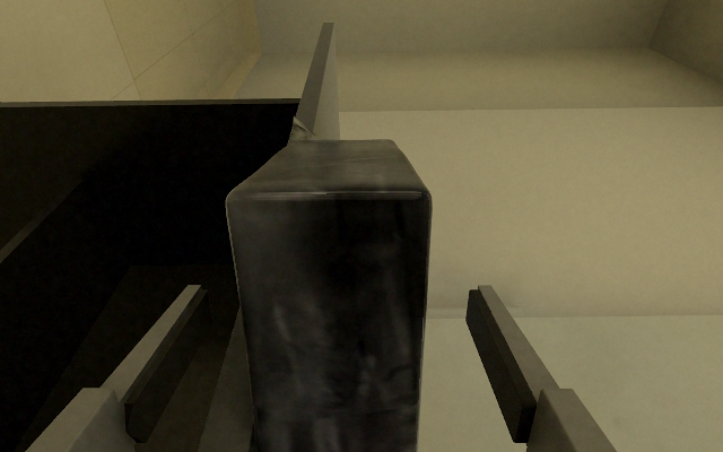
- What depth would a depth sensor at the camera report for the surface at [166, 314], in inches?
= 4.4
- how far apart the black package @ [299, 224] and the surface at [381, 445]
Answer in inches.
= 2.9
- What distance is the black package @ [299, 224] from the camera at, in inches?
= 3.7
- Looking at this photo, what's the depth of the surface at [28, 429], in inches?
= 19.8
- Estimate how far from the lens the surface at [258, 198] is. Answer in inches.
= 3.6
